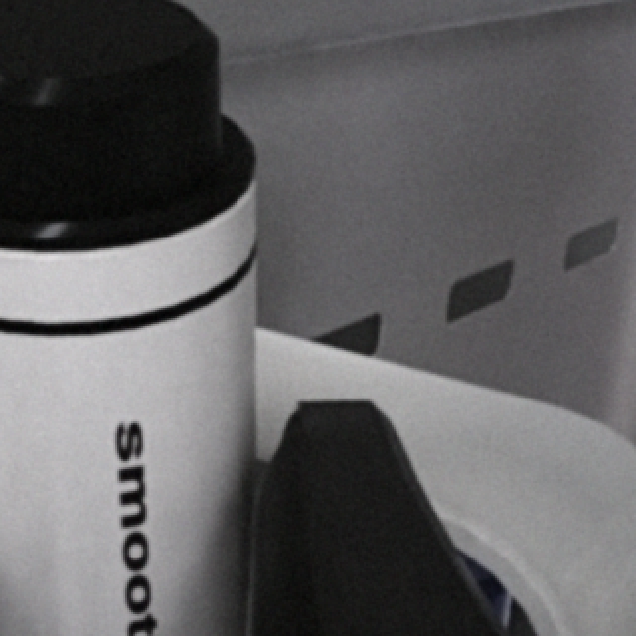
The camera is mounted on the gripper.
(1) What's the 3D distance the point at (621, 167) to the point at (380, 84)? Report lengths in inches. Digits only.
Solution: 3.5
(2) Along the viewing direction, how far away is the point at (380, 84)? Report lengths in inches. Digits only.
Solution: 9.0
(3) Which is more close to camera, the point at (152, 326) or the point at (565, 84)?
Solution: point at (152, 326)
